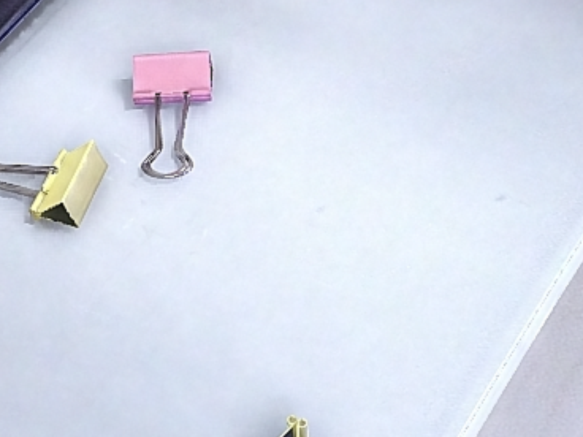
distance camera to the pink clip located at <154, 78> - 39.4 cm
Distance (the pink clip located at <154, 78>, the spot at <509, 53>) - 11.5 cm
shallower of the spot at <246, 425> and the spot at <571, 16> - The spot at <246, 425>
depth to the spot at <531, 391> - 39.1 cm
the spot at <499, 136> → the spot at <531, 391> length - 8.0 cm
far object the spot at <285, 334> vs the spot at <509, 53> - The spot at <509, 53>
